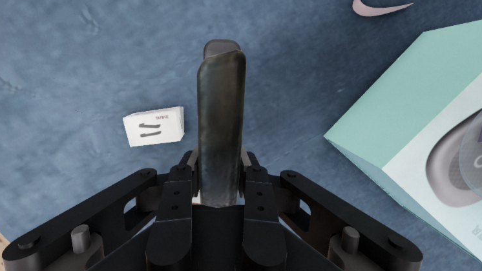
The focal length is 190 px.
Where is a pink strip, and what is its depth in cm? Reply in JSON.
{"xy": [358, 6], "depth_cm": 22.4}
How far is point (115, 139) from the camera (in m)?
0.252
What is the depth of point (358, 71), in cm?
24.4
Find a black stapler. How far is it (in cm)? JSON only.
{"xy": [220, 77], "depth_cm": 9.6}
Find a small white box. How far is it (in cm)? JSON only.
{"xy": [166, 131], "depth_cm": 22.2}
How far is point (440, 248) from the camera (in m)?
0.294
